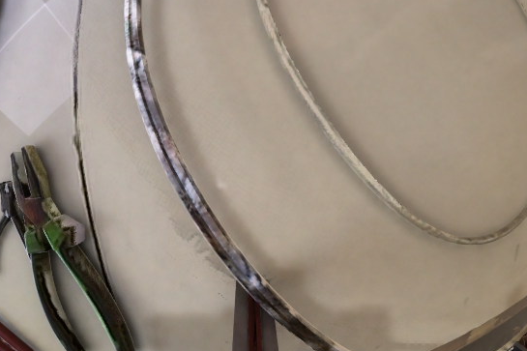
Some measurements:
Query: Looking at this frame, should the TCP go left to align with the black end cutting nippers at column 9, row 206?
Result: yes
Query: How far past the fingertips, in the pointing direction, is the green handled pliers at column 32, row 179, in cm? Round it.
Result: 3
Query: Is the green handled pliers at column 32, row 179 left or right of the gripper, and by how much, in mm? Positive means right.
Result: -133
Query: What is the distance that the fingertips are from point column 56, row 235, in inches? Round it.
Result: 5
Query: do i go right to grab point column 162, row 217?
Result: no
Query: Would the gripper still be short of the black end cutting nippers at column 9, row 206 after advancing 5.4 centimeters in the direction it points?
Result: no
